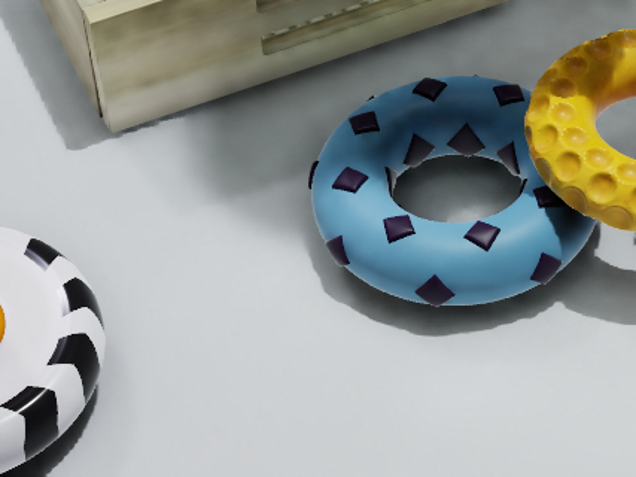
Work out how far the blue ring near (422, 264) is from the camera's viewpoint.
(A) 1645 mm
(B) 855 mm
B
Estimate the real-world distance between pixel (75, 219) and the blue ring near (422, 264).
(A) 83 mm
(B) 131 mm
B
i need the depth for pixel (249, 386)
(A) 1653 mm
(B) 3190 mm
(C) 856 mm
C
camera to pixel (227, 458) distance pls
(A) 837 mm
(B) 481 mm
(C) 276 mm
A
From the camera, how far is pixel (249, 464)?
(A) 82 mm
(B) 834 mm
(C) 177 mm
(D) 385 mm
B
